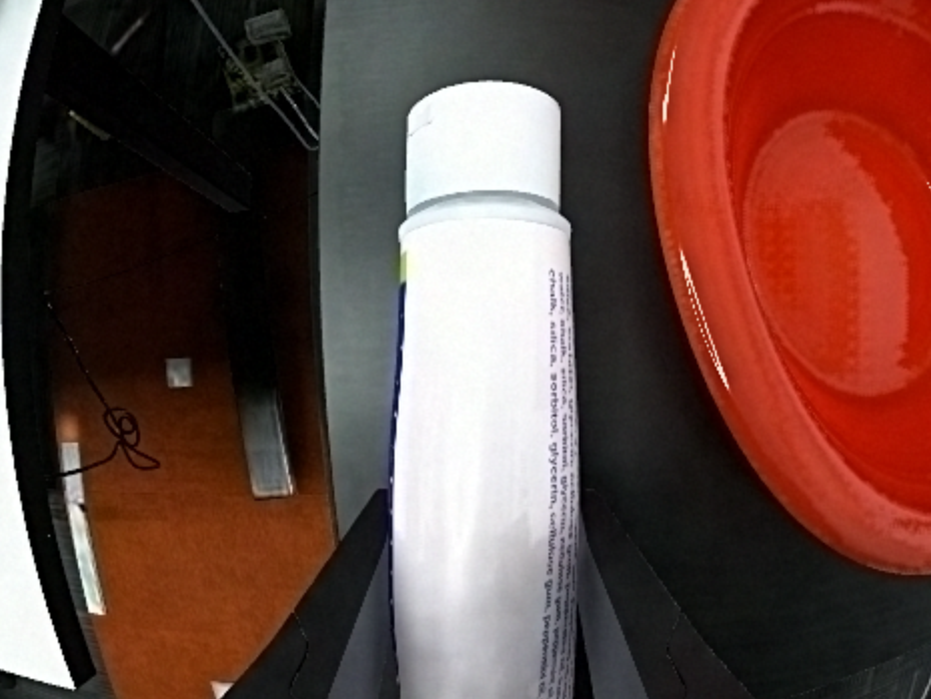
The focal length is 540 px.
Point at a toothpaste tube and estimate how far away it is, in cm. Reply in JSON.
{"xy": [479, 365], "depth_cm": 8.4}
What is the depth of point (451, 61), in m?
0.143
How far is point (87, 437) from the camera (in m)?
0.864
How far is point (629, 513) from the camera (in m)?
0.139
